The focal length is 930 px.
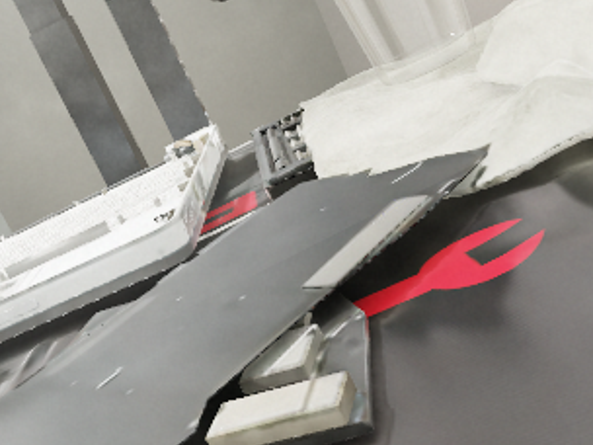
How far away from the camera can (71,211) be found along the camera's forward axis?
0.638 meters

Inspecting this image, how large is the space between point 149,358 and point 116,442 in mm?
56

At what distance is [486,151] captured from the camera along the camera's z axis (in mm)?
366

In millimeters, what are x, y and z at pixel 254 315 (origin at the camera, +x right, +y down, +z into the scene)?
(-14, 31, 310)

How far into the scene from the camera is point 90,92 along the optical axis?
1042mm

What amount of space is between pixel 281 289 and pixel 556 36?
166 mm

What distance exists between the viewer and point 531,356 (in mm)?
238

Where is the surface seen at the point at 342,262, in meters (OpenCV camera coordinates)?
(0.015, 0.014, 0.319)

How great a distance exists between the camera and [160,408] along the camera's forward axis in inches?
10.51

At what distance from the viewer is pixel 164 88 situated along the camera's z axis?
41.38 inches

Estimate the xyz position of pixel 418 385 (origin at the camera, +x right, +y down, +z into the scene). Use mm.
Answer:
(32, 44, 251)

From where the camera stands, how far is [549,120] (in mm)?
352

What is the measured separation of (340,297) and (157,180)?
303mm

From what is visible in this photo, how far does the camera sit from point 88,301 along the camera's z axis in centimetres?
43.6

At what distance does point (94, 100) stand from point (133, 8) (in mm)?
111

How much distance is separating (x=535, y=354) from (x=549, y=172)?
0.408 ft

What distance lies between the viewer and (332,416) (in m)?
0.235

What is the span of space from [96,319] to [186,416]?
0.431ft
